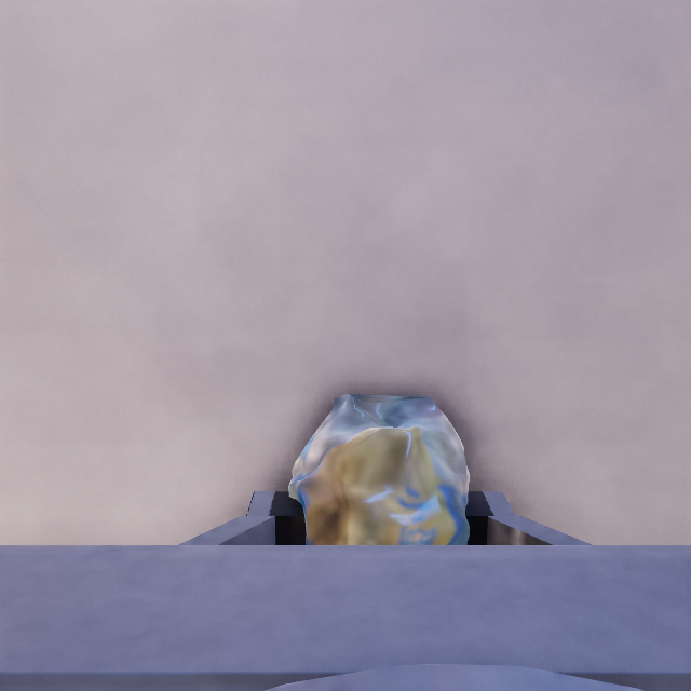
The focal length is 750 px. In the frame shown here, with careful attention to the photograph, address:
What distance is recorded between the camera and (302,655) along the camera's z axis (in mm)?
98

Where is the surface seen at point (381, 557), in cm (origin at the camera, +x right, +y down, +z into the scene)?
(0.6, 3.5, 12.3)

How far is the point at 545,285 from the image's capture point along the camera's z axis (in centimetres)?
18.4

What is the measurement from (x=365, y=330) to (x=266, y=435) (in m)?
0.037

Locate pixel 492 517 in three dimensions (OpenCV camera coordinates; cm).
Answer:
(3.2, 3.7, 16.2)

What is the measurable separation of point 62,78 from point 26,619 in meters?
0.124

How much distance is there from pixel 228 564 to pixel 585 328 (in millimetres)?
109

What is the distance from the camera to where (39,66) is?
0.174 metres

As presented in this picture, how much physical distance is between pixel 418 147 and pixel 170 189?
60 millimetres

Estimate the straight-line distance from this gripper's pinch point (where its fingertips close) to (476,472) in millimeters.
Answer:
29

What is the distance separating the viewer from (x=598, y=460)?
19.2 cm

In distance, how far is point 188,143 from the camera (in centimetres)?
17.8

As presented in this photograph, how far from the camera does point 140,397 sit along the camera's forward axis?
0.190 metres

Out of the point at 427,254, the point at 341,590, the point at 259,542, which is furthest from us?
the point at 427,254

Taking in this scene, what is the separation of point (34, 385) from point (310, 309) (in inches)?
2.86

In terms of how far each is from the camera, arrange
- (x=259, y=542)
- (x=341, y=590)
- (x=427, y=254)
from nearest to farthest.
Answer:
(x=341, y=590), (x=259, y=542), (x=427, y=254)

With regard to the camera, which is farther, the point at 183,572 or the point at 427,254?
the point at 427,254

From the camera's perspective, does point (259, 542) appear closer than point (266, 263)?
Yes

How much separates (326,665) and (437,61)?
134mm

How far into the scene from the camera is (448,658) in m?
0.098

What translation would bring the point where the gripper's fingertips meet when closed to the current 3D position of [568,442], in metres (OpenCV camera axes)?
(0.049, -0.017, 0.008)

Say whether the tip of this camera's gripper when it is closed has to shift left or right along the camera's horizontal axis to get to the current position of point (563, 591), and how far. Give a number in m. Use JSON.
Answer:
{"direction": "right", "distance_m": 0.025}

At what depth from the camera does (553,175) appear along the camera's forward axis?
179 mm

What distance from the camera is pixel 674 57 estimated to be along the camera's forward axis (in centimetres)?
17.4

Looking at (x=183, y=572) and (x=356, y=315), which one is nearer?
(x=183, y=572)

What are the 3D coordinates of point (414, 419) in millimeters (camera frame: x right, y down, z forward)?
(16, 17, 177)
